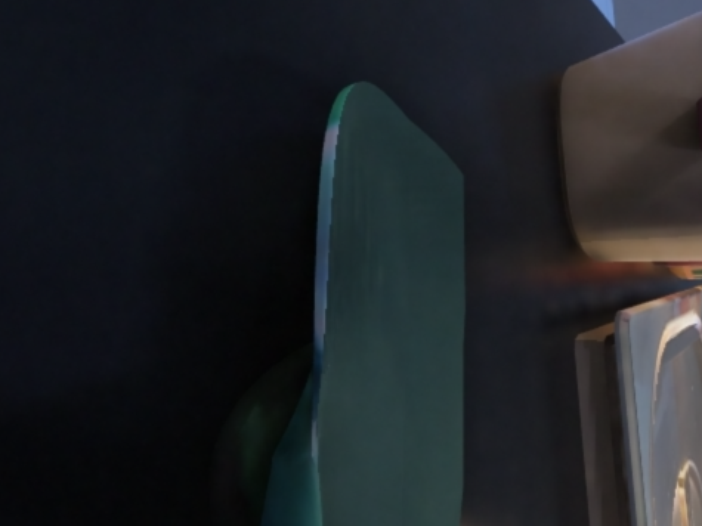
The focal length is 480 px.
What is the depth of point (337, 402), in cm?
8.6
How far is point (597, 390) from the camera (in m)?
0.210
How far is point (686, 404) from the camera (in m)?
0.312
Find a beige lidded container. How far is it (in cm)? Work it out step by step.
Position in the image: (643, 157)
Edge pixels: (627, 43), (654, 261)
Size in the image = sqrt((654 - 627)^2 + (261 - 43)^2) = 220 px
Real size: about 9.3 cm
Distance = focal length * real size / size in the image = 480 * 9.3 / 220 = 20.3 cm
